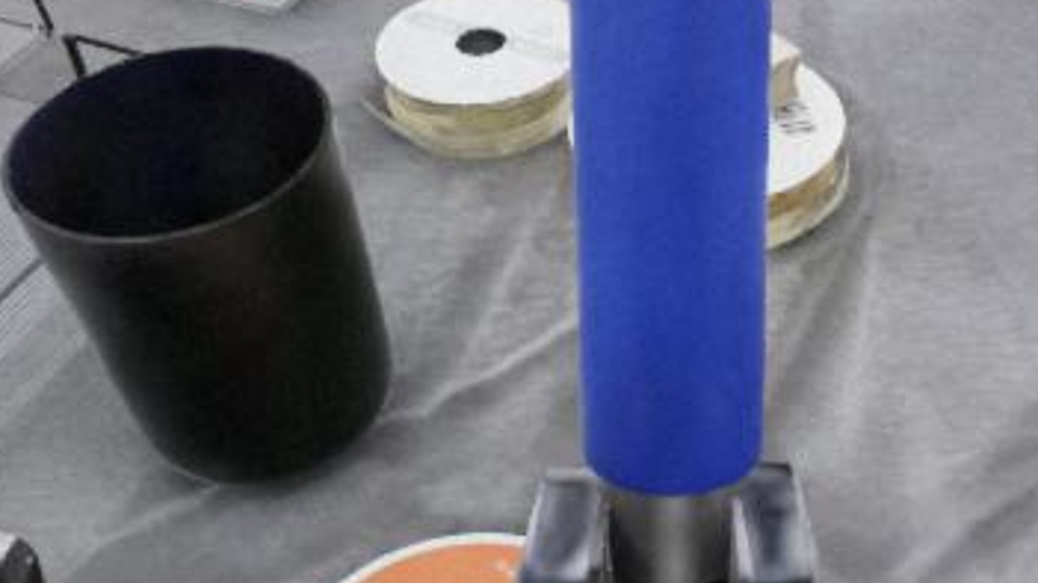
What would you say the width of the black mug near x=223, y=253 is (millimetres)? I'd estimate 80 mm.
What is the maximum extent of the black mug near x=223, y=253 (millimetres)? Roughly 123 mm at its longest.
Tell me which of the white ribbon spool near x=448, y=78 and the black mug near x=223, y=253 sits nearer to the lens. Looks like the black mug.
